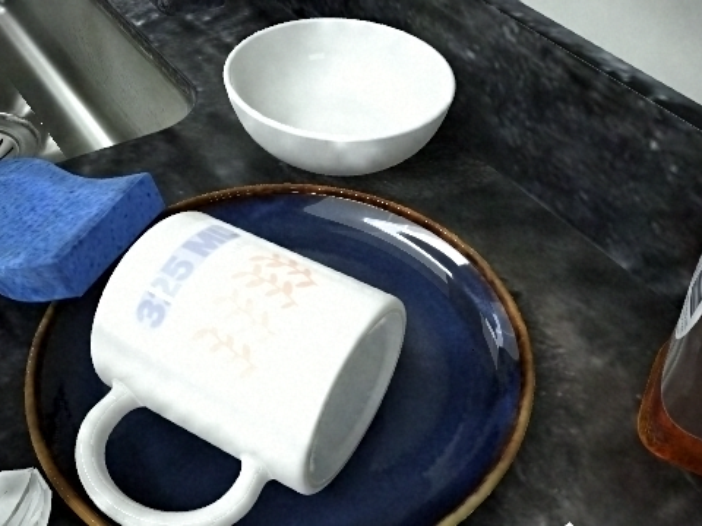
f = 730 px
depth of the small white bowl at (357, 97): 496 mm.
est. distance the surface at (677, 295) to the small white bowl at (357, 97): 243 mm.
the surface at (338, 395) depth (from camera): 263 mm.
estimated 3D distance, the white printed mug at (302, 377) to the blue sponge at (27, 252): 153 mm.
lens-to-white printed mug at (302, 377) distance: 244 mm.
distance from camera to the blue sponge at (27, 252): 323 mm.
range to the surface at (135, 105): 637 mm.
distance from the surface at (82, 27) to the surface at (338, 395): 549 mm.
